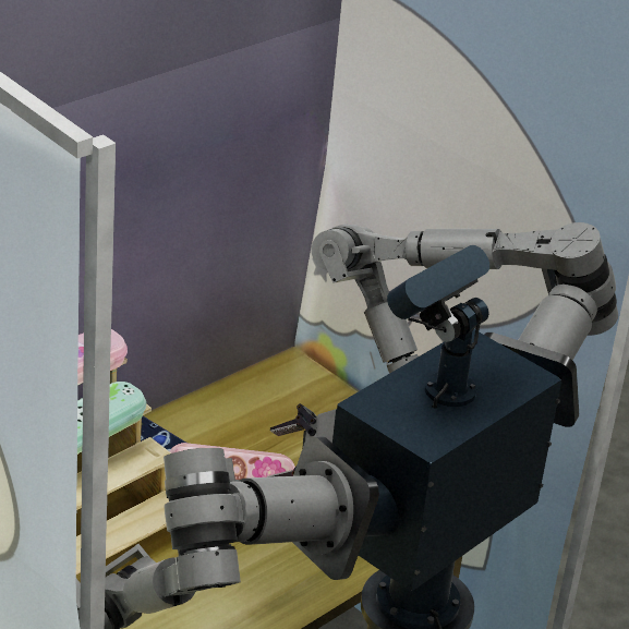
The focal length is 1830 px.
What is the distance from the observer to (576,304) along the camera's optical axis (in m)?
2.618

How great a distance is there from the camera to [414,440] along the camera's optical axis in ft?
7.553

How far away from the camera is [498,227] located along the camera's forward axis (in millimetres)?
2970

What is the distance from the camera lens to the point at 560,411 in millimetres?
2591

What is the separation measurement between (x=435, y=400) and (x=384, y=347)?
449mm

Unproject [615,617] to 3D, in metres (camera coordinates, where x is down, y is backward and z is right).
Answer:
(0.661, -3.988, 0.656)

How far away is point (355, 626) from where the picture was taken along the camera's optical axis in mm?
3898

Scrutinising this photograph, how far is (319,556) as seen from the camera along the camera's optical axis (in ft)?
7.612

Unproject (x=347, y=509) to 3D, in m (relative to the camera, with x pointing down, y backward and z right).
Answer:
(0.242, -2.268, 0.041)

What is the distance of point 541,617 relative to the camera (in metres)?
3.194

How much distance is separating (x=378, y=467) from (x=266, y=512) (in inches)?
7.70

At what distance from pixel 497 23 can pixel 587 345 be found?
0.527m

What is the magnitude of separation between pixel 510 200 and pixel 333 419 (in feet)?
1.482

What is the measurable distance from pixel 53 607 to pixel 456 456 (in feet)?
1.761

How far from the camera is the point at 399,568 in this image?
93.96 inches

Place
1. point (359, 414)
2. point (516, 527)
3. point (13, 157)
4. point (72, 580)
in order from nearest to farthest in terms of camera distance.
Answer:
point (13, 157), point (72, 580), point (359, 414), point (516, 527)

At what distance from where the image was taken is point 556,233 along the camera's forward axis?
2.653 m

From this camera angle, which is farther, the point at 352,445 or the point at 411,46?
the point at 411,46

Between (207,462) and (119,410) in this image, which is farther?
(119,410)

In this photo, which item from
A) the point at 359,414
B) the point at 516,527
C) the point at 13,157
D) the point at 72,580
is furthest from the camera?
the point at 516,527

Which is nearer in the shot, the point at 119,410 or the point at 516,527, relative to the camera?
the point at 119,410

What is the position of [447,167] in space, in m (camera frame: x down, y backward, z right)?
(-0.241, -3.006, 0.218)

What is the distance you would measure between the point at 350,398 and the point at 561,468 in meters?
0.776
